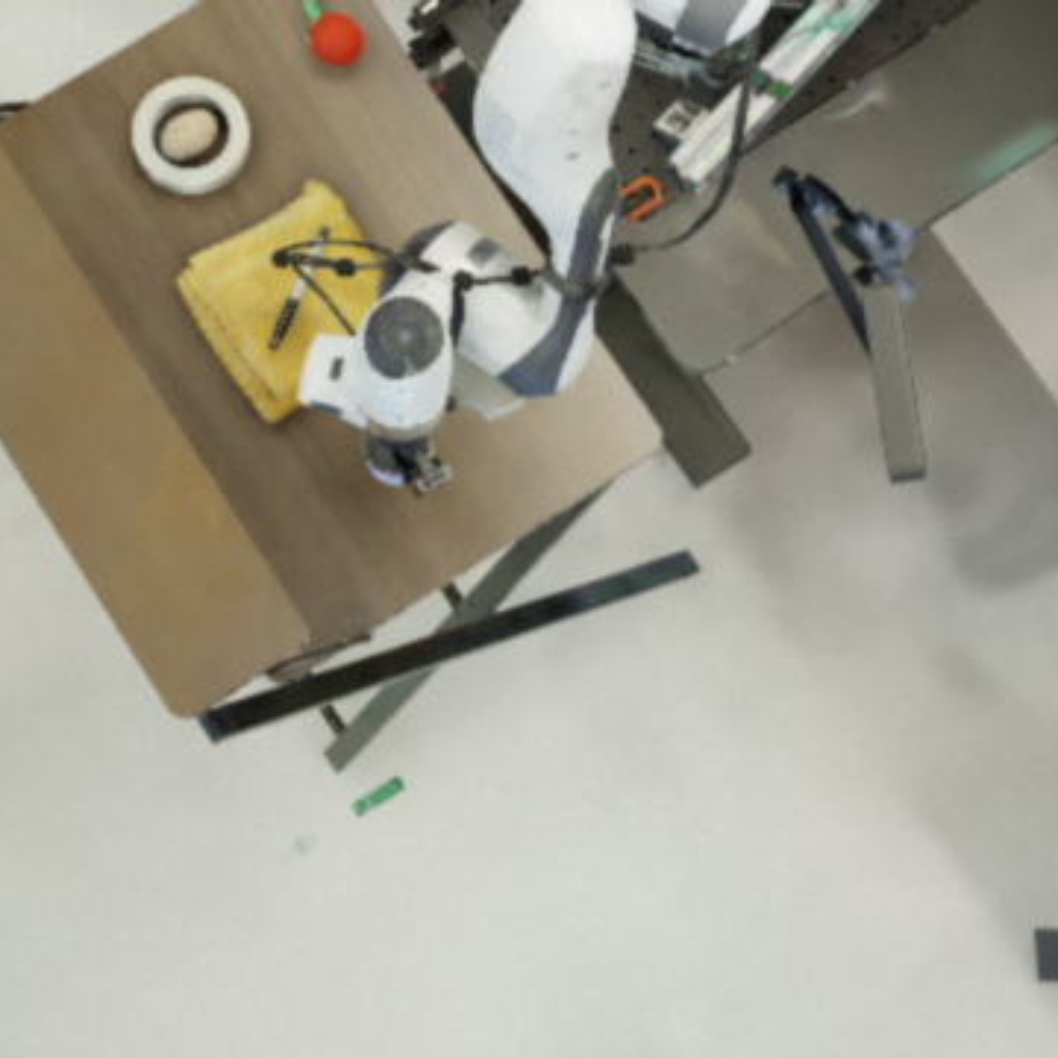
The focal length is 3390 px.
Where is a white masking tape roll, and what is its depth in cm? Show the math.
Location: (142, 139)
Endpoints: (132, 135), (249, 135)
Apparent size = 249 - 132 = 117 px
Actual size ≈ 11.4 cm
Distance from the camera = focal length × actual size / apparent size = 3390 × 11.4 / 117 = 330.3 cm
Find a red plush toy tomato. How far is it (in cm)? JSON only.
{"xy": [330, 36], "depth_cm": 331.3}
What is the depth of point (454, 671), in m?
3.95
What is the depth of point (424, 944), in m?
3.89
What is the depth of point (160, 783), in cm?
392.8
